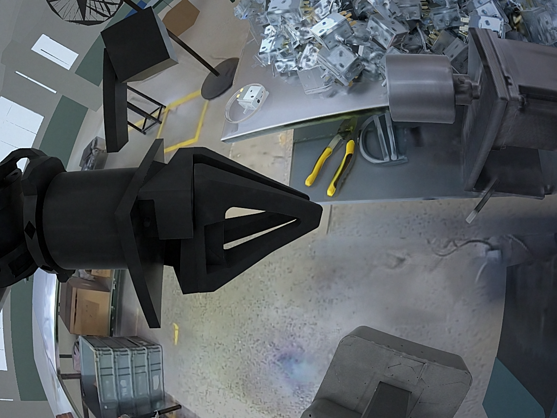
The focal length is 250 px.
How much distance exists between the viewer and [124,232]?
7.6 cm

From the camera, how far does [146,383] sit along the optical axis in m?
1.356

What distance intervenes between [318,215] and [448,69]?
0.165 metres

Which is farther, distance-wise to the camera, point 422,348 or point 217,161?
point 422,348

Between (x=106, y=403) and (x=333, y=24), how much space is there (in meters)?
2.084

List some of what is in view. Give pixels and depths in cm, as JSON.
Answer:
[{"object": "dark grey machine", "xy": [522, 83], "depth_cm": 10.7}, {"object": "grey plastic crates", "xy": [155, 355], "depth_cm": 149.7}, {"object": "crate", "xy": [104, 391], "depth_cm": 106.4}]

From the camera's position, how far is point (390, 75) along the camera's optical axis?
177mm

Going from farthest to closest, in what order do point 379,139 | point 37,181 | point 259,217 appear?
1. point 379,139
2. point 259,217
3. point 37,181

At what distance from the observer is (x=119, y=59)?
0.232 feet

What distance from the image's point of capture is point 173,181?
3.99 inches

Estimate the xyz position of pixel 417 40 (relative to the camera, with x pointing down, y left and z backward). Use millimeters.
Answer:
(-223, -184, -247)

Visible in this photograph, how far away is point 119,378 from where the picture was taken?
119.3cm

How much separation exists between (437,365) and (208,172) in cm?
88.0

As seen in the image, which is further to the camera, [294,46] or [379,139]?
[379,139]

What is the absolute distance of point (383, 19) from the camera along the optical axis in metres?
0.224

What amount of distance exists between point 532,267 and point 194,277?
90.6 cm

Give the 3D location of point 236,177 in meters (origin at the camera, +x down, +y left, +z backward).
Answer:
(-0.015, 0.020, -0.118)

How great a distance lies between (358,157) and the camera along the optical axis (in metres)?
0.370
